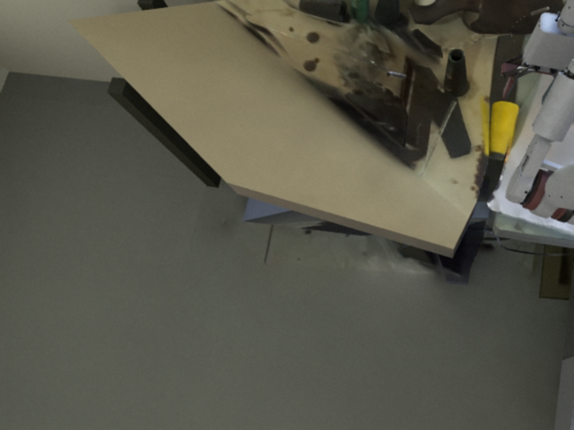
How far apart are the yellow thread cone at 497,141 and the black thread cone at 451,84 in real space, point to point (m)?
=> 0.15 meters
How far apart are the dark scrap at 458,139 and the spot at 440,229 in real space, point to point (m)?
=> 0.20 meters
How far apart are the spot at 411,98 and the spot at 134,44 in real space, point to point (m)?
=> 0.72 meters
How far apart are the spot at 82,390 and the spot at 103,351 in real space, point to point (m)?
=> 0.15 meters
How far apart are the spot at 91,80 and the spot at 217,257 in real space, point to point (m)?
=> 0.99 meters
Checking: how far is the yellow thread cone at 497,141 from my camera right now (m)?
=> 1.20 meters
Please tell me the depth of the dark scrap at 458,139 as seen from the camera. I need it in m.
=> 1.22 meters
